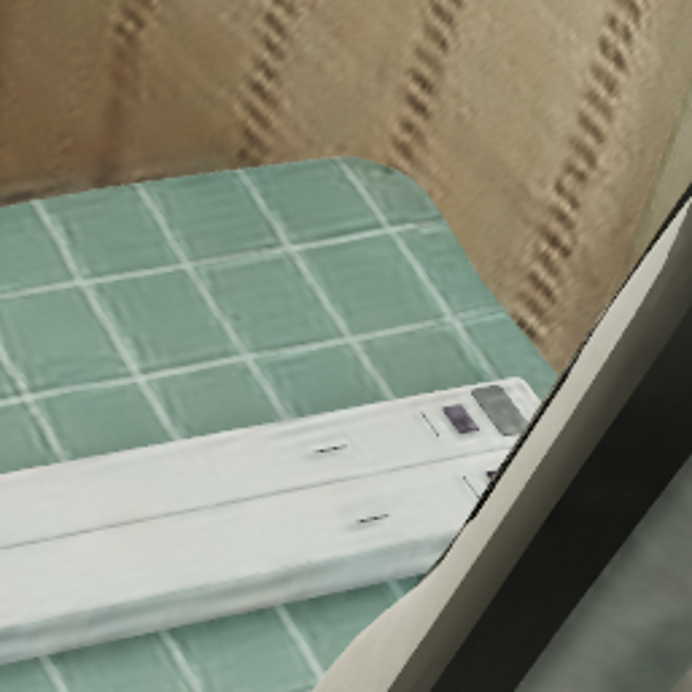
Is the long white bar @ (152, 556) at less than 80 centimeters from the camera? No.
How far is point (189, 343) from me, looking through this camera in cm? 110.0 centimeters.
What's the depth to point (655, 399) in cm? 41.7 centimeters.
